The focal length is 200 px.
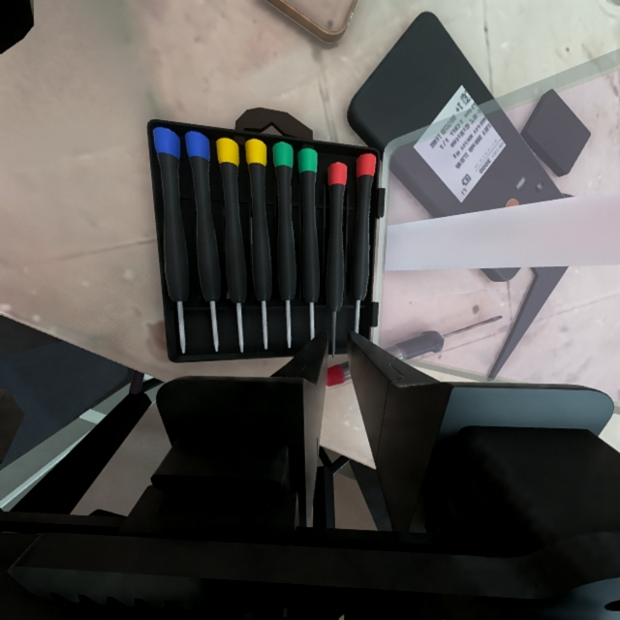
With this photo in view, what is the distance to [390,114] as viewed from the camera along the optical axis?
0.12 metres

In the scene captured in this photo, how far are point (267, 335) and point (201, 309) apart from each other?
4.0 cm

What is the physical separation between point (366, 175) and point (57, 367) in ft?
1.03

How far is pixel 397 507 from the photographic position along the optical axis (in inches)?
2.22

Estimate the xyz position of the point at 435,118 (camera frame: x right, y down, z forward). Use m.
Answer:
(0.075, -0.114, 0.121)

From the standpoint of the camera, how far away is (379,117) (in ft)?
0.38

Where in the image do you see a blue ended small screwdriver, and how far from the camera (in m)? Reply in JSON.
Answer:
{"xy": [208, 283], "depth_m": 0.107}

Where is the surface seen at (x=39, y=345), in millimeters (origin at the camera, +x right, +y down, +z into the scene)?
(-224, 29, 168)

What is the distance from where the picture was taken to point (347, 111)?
0.391 feet

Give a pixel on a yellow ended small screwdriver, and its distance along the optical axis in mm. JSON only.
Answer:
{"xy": [256, 167], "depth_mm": 104}

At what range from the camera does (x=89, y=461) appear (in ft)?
0.76

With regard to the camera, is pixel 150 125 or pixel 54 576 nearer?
pixel 54 576

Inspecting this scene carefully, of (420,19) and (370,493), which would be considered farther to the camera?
(370,493)

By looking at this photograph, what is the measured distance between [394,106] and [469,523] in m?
0.17

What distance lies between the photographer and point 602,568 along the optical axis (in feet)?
0.07

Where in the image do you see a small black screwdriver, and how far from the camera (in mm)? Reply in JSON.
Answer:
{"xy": [335, 301], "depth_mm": 118}

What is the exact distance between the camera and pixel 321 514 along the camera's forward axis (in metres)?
0.33

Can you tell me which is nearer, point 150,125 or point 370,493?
point 150,125

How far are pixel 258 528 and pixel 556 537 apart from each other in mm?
40

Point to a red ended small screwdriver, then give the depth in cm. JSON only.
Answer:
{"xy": [359, 253], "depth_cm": 11.9}

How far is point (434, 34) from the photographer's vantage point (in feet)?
0.38
